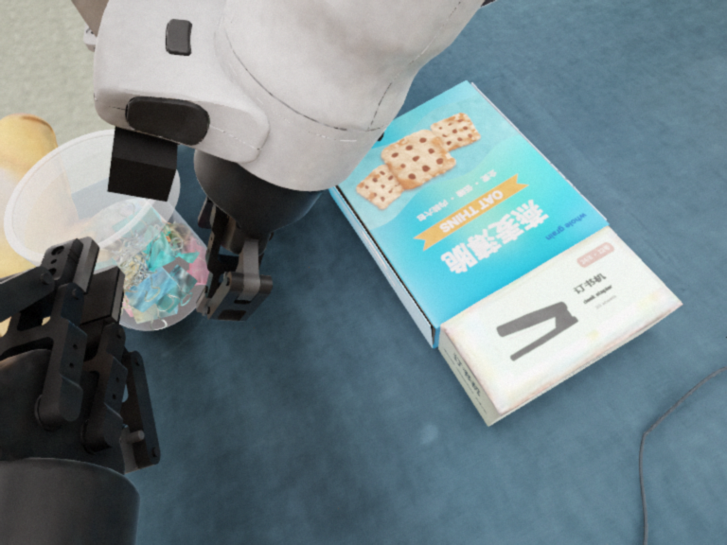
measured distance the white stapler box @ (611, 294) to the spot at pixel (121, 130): 0.272 metres
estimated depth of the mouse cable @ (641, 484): 0.277 metres
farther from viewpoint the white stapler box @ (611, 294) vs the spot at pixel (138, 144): The white stapler box @ (611, 294)
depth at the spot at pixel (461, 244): 0.304 metres
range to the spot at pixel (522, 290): 0.281 metres
